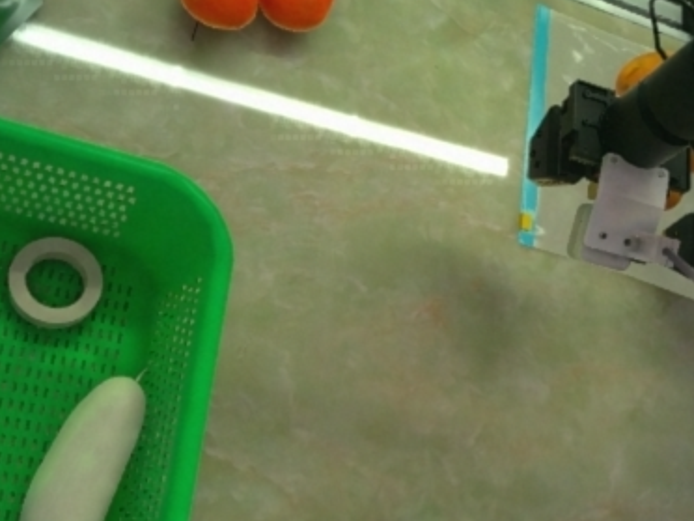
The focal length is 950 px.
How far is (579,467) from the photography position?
31.80 inches

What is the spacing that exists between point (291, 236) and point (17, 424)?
0.246 metres

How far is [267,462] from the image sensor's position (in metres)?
0.707

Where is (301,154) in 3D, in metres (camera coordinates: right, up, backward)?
(-0.037, 0.087, -0.788)

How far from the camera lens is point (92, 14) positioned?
2.465ft

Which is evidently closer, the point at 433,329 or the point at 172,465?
the point at 172,465

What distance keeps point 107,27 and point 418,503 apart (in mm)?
440

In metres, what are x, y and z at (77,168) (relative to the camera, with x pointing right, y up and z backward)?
(-0.170, 0.057, -0.621)

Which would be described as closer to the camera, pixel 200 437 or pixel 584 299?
pixel 200 437

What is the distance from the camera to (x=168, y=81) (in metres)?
0.761

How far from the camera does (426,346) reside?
2.570ft

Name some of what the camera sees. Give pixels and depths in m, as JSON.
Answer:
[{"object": "green plastic basket", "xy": [183, 245], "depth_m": 0.659}, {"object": "beige tape roll", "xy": [88, 271], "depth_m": 0.674}]

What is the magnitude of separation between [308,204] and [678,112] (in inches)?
11.87

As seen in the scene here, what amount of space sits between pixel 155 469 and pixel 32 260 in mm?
169

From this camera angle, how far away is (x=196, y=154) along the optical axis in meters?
0.753

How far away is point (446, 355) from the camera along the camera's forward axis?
0.788m

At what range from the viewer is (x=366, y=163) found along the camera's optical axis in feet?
2.653

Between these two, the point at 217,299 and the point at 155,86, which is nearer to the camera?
the point at 217,299
